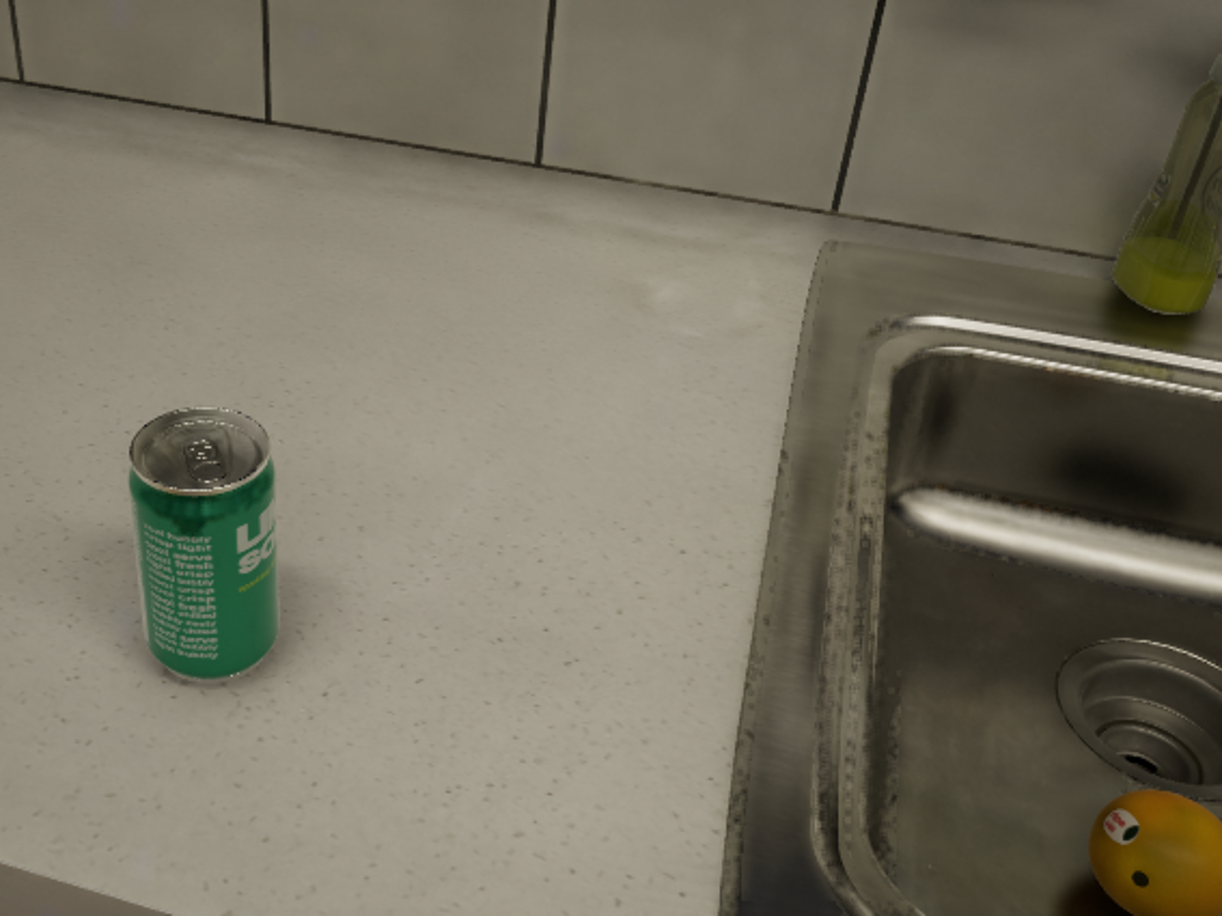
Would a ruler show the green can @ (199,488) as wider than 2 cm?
Yes
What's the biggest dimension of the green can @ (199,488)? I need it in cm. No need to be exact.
11 cm
